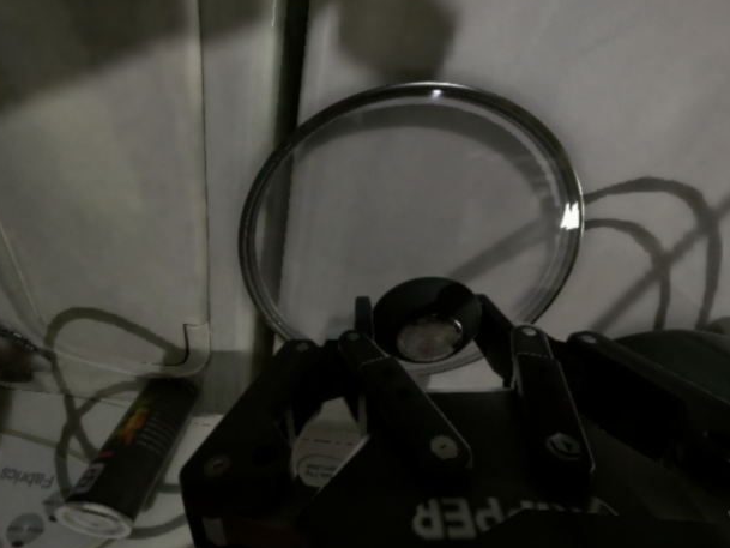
Question: Could you estimate how far the spoon @ (12, 351) is from the camera in inches?
Answer: 9.1 inches

Question: Next: the spot at (6, 113) or the dark cylindrical container @ (113, 483), which is closer to the camera?
Answer: The spot at (6, 113)

Question: The spot at (549, 422): more than 1.3 inches from the lens or not?
Answer: Yep

Question: distance camera the spot at (156, 85)
Use inches.
Answer: 5.3 inches

Question: What's the z-distance of the spot at (227, 182) from the camera in inches?
Answer: 6.5 inches

Question: I'd like the distance from the camera to the spot at (359, 450). Use inches.
Answer: 3.0 inches

Question: Are the camera and the spot at (614, 488) separated by more than 1 inch?
Answer: Yep

